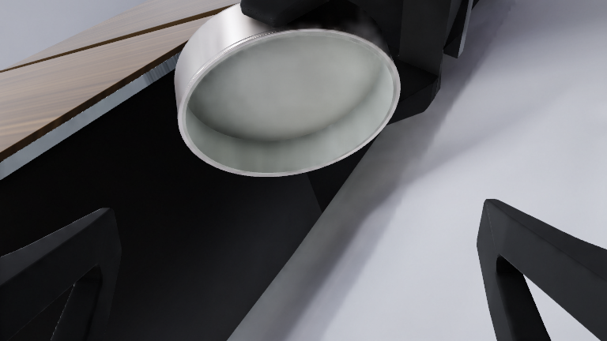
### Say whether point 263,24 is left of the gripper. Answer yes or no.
Yes

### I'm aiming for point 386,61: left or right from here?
Right

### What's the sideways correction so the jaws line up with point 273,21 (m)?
Left by 0.007 metres

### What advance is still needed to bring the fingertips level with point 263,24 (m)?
0.057 metres

